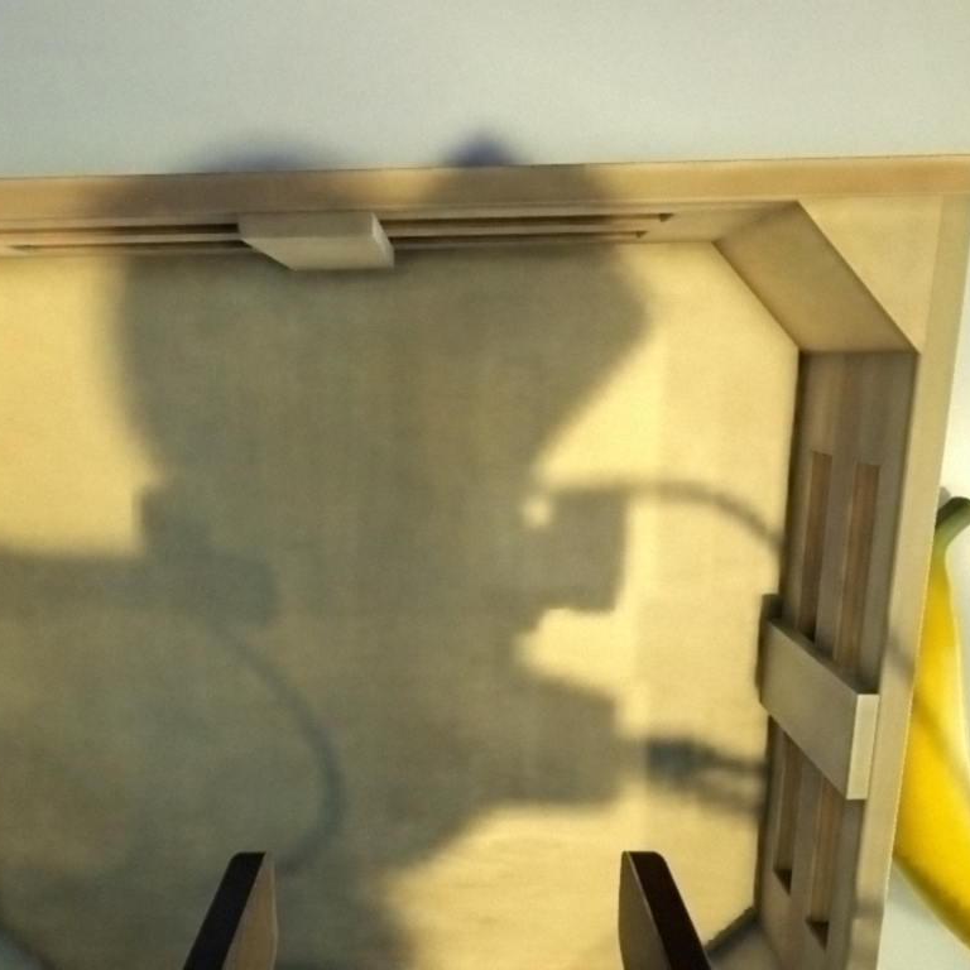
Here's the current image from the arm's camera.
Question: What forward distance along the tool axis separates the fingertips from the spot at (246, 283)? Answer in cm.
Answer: ~9 cm

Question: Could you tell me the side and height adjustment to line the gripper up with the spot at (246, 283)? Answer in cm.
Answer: 6 cm to the left, 12 cm up

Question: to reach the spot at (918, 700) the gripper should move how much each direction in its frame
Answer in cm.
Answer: 14 cm to the right, 0 cm up, 6 cm forward

